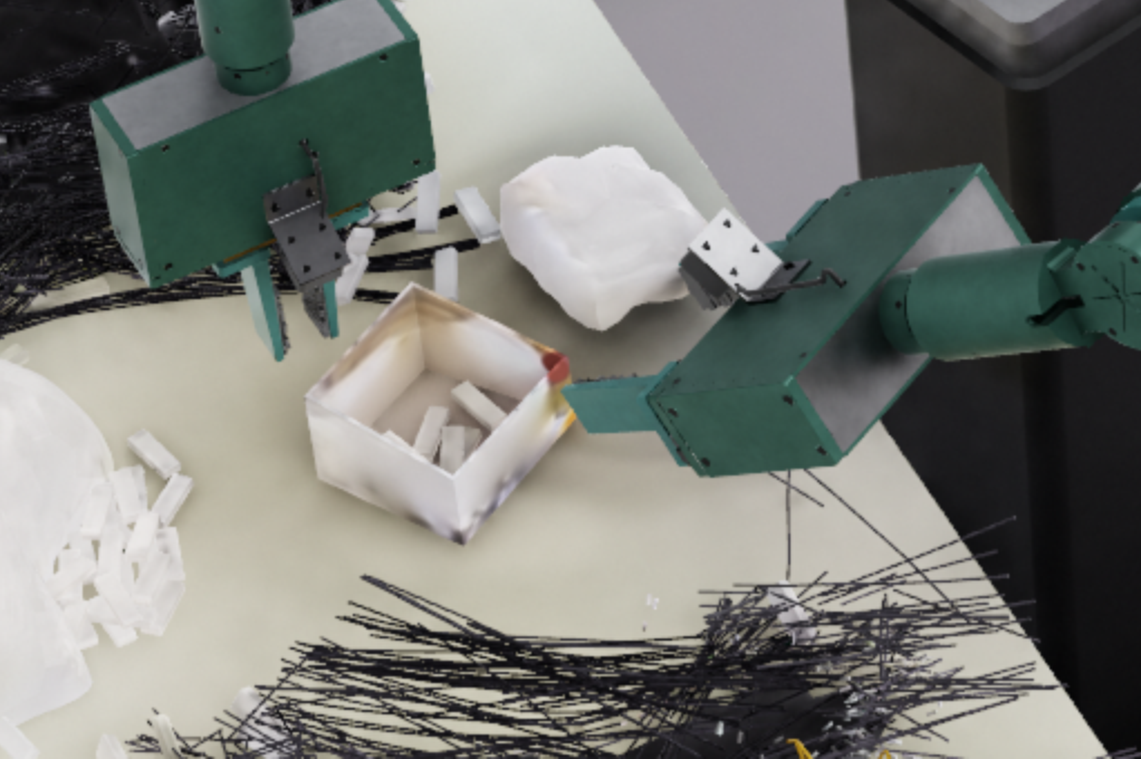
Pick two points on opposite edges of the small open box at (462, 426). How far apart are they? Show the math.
Actual span ~ 11.0 cm
Edges: (333, 364), (535, 461)
Span in the image = sqrt((535 - 333)**2 + (461 - 364)**2) = 224 px
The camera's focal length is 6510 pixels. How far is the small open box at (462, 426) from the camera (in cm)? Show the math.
Depth = focal length * actual span / span in the image = 6510 * 11.0 / 224 = 319.7 cm
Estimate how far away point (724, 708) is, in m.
3.036
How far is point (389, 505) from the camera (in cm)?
314.8
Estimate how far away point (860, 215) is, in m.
2.764
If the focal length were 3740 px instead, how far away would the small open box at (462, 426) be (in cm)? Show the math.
Depth = focal length * actual span / span in the image = 3740 * 11.0 / 224 = 183.7 cm
